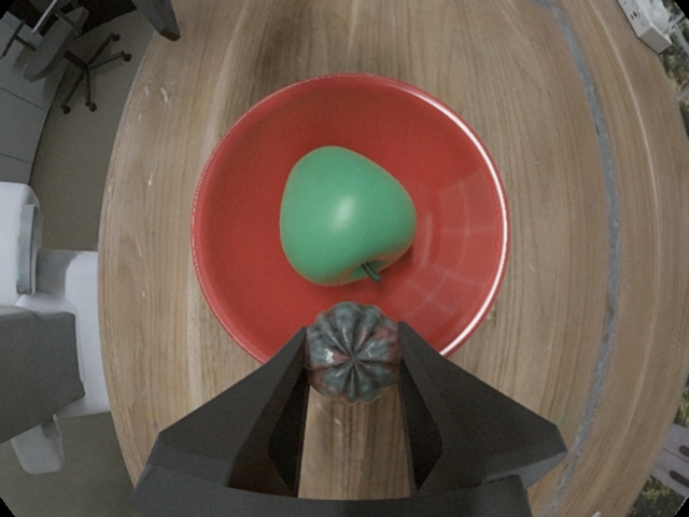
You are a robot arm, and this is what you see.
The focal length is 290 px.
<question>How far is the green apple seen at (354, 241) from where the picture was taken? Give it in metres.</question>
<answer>Its depth is about 0.113 metres.</answer>
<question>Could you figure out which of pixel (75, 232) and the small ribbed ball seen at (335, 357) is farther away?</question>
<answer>The farther one is pixel (75, 232).</answer>
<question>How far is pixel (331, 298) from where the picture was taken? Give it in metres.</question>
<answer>0.170 metres.</answer>
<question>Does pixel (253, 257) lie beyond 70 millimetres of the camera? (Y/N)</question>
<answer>Y</answer>
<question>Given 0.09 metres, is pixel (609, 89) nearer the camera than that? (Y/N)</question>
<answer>N</answer>
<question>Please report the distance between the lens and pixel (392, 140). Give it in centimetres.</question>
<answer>Roughly 15.9 centimetres.</answer>
